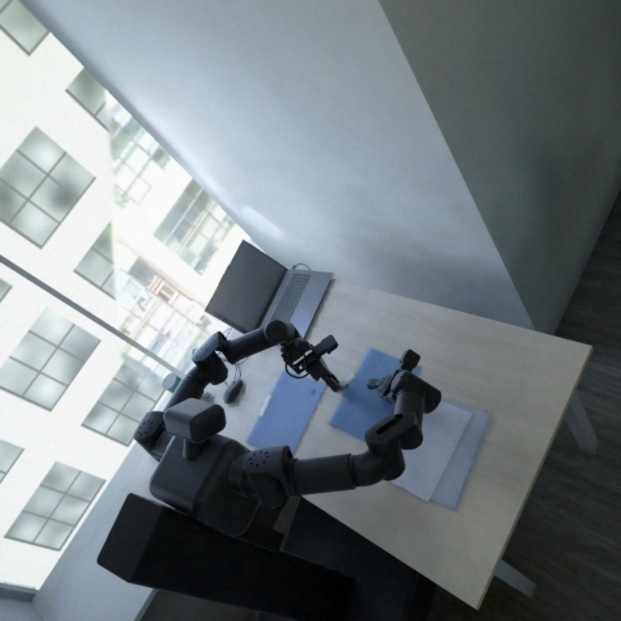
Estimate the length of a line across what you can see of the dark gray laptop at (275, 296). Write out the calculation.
Real span ~ 42.8 cm
Edge pixels: (224, 273), (315, 315)
Span in pixels = sqrt((315 - 224)**2 + (315 - 273)**2) = 100 px
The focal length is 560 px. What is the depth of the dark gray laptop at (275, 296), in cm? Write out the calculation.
Depth = focal length * real span / span in pixels = 560 * 42.8 / 100 = 239.7 cm
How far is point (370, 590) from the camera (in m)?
2.010
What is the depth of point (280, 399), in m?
2.128
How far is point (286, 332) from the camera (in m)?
1.818
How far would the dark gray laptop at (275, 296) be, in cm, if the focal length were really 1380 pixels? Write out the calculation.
Depth = focal length * real span / span in pixels = 1380 * 42.8 / 100 = 590.6 cm
